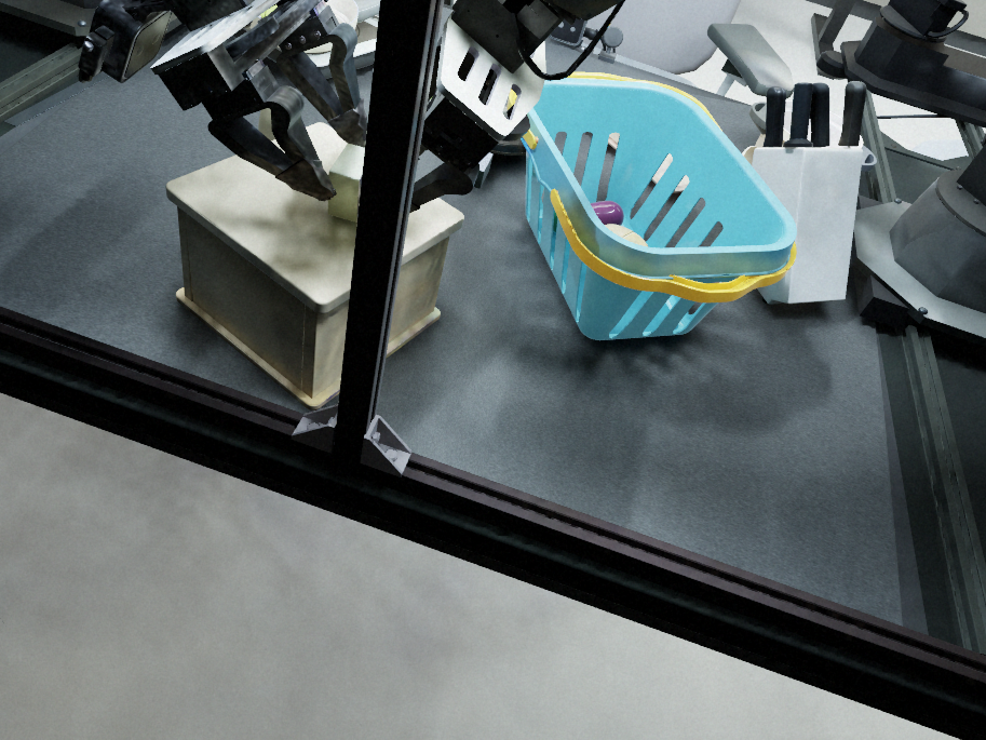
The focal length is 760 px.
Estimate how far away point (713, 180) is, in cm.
66.2
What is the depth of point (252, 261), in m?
0.479
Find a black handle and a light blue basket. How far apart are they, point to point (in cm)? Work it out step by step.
Black handle: pixel (800, 90), depth: about 66.0 cm
Light blue basket: pixel (637, 300), depth: about 68.3 cm
Difference in the image plane: about 22.9 cm
Depth difference = 68.3 - 66.0 = 2.3 cm
Straight-line distance = sqrt(difference in the image plane^2 + depth difference^2) = sqrt(22.9^2 + 2.3^2) = 23.0 cm
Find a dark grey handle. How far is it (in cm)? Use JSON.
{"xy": [858, 96], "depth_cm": 66.7}
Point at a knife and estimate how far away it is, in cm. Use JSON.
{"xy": [773, 112], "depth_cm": 69.3}
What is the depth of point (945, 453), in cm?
61.1
